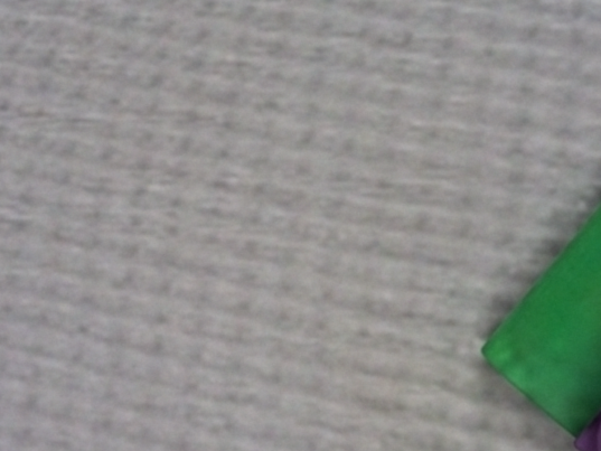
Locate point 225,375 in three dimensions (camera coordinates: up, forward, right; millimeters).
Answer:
(-40, 354, -20)

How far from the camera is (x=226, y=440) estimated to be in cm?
35.2

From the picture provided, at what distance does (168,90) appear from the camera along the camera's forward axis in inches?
14.44

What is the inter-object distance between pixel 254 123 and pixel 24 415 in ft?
0.337

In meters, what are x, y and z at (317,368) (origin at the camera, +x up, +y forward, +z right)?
(-0.038, 0.348, 0.004)

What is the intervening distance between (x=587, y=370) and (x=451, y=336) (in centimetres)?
5.2

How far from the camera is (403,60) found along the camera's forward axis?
0.350m

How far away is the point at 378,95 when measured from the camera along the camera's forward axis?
351 millimetres

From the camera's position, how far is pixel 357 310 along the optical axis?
13.64 inches

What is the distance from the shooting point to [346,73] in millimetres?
354

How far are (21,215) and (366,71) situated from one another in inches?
4.16

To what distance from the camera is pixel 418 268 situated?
343 mm

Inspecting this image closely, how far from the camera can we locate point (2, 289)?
373 millimetres

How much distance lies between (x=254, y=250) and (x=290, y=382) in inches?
1.44

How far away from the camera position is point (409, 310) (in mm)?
343

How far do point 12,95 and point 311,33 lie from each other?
89mm

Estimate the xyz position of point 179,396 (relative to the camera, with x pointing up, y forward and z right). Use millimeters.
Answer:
(-46, 356, -32)
